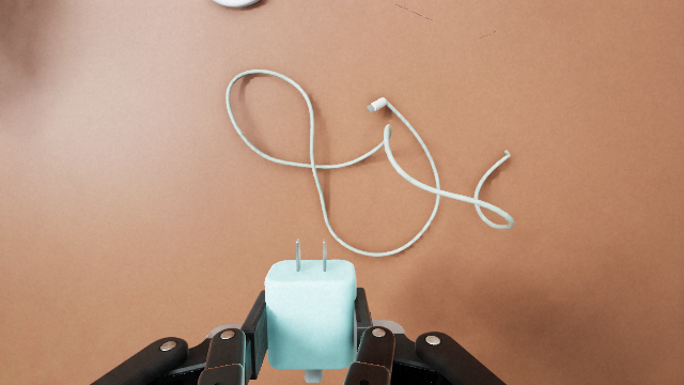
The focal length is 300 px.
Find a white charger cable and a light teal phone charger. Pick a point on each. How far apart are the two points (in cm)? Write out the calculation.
White charger cable: pixel (383, 103), depth ~ 27.2 cm
Light teal phone charger: pixel (324, 317), depth ~ 13.6 cm
Offset in the image plane ~ 14.3 cm
Depth offset = 27.2 - 13.6 = 13.6 cm
Total distance = sqrt(offset in the image plane**2 + depth offset**2) = sqrt(14.3**2 + 13.6**2) = 19.7 cm
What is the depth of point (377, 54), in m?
0.28
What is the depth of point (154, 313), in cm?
31.3
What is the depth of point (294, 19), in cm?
27.2
